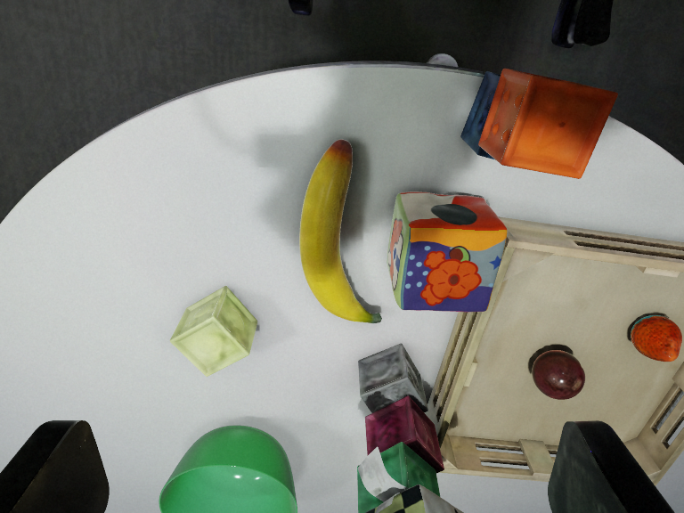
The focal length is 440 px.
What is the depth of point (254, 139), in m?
0.379
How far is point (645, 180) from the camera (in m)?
0.400
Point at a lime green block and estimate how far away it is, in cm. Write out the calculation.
Location: (199, 337)
Edge pixels: (187, 358), (245, 306)
Span in the image = sqrt((245 - 187)^2 + (358 - 306)^2) = 78 px
Physical span ≈ 7.5 cm
Depth = focal length * physical span / span in the image = 440 * 7.5 / 78 = 42.3 cm
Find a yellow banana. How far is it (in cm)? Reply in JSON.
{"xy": [324, 283], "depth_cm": 40.5}
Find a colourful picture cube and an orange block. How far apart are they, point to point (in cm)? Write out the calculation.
Colourful picture cube: at (426, 242), depth ≈ 33.9 cm
Orange block: at (537, 136), depth ≈ 27.5 cm
Difference across the image ≈ 8.5 cm
Depth difference = 33.9 - 27.5 = 6.4 cm
Straight-line distance = sqrt(difference across the image^2 + depth difference^2) = sqrt(8.5^2 + 6.4^2) = 10.6 cm
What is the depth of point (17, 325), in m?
0.471
